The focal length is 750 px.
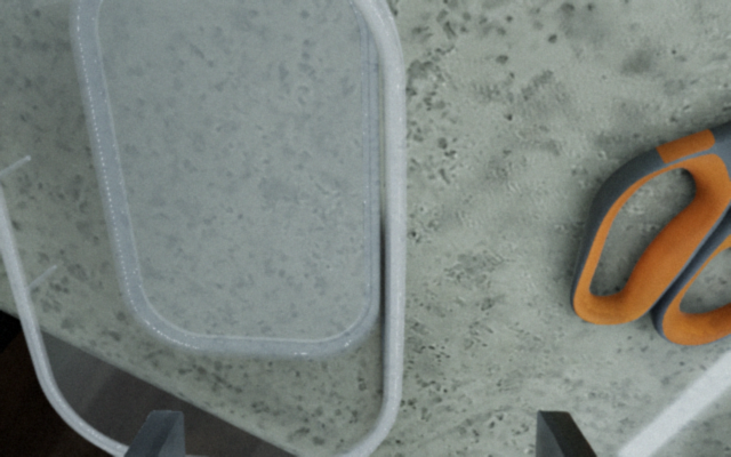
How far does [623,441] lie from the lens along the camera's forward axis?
1.070ft

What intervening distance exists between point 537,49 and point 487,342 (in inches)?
4.79

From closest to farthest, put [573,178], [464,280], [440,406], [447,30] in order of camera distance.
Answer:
[447,30], [573,178], [464,280], [440,406]

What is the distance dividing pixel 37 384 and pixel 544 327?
1439 millimetres

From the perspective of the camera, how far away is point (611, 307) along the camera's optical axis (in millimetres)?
282

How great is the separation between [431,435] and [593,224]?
0.128 m

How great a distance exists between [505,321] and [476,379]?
32 millimetres

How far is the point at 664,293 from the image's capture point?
27.0 cm

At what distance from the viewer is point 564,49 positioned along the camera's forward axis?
0.251m

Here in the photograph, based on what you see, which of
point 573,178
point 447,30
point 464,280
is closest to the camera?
point 447,30

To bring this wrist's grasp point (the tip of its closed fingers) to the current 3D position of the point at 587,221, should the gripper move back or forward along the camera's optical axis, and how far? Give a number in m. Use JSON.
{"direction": "forward", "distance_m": 0.074}

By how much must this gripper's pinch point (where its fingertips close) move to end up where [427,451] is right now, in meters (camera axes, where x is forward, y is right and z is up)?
(0.143, 0.029, -0.049)

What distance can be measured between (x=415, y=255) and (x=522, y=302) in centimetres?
4.7

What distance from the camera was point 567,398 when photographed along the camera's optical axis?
318mm

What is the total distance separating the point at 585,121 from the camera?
0.858 feet

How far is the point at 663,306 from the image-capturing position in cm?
27.2

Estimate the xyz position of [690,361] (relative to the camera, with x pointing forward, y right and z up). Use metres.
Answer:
(0.303, 0.132, -0.054)

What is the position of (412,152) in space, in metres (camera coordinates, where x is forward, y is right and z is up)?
(0.274, 0.017, 0.028)

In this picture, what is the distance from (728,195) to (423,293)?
0.382 feet

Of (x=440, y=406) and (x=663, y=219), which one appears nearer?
(x=663, y=219)

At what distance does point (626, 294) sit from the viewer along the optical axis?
11.00 inches

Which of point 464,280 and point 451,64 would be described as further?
point 464,280

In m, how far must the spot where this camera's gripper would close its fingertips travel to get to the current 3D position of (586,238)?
0.119

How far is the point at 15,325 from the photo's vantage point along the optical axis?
93.4 centimetres

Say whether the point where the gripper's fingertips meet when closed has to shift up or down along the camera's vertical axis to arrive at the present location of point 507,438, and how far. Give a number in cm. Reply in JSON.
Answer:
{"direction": "down", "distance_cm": 4.1}

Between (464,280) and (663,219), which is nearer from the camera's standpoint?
(663,219)

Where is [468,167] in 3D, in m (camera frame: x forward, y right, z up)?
(0.274, 0.038, 0.022)
